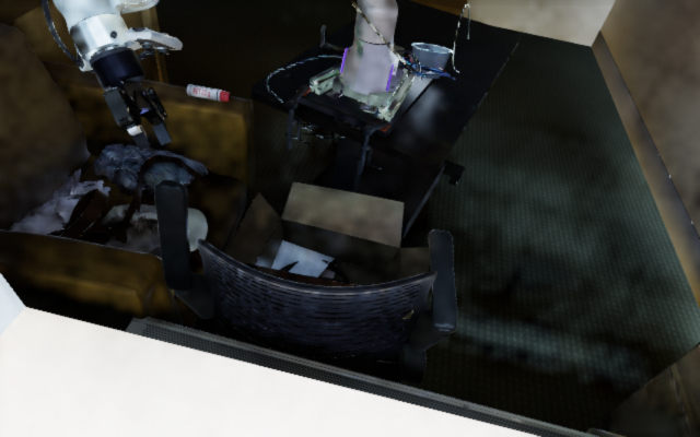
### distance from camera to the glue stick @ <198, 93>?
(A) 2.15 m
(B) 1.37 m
(B)

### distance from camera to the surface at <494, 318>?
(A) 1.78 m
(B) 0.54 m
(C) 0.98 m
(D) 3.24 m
(A)

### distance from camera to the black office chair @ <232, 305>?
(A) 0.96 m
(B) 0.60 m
(A)

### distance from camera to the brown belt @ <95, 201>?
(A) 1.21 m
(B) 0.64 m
(A)

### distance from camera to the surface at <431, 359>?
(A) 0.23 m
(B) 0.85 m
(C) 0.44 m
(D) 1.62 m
(D)

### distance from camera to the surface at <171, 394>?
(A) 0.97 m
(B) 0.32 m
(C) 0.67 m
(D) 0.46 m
(C)

